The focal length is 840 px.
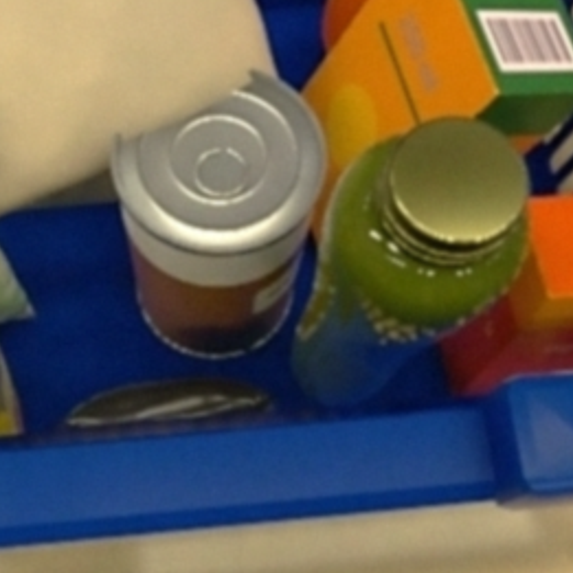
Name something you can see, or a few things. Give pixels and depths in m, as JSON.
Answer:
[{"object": "can", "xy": [196, 218], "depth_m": 0.251}]

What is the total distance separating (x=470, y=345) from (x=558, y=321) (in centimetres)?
5.1

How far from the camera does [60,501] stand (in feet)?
0.428

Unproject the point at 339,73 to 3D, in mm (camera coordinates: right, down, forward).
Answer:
(20, -81, 324)

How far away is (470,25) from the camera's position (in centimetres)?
25.9

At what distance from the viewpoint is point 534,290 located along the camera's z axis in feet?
0.855

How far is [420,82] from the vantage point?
11.10 inches

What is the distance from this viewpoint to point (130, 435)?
139mm

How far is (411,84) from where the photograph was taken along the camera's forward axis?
28.6 cm

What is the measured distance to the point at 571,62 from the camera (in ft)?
0.888

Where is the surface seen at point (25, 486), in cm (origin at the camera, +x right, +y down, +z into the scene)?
(-4.2, 3.2, 13.1)

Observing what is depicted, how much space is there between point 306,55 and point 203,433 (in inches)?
11.77

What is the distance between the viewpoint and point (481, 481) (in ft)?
0.453
